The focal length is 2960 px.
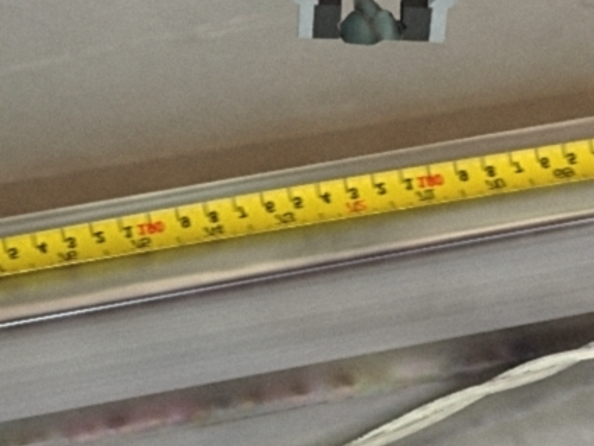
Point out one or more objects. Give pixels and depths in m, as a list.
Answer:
- yellow measuring tape (155, 229): 1.021 m
- cream twisted cord (515, 379): 1.045 m

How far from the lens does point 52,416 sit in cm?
104.8

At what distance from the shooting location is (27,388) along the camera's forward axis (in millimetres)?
1019

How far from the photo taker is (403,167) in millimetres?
1047

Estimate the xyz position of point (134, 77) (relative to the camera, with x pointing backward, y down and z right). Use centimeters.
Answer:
(-117.1, -5.8, -6.4)

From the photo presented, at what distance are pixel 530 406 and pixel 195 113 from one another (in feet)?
0.63

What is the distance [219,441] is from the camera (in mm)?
1041

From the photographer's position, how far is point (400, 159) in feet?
3.45

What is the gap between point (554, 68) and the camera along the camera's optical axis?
1.18 metres

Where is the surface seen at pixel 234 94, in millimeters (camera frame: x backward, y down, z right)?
(-1165, -51, -24)

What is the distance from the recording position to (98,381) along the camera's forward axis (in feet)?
3.36

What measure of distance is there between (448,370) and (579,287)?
0.184ft

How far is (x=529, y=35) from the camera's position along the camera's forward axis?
3.912 ft

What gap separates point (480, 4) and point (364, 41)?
0.679ft
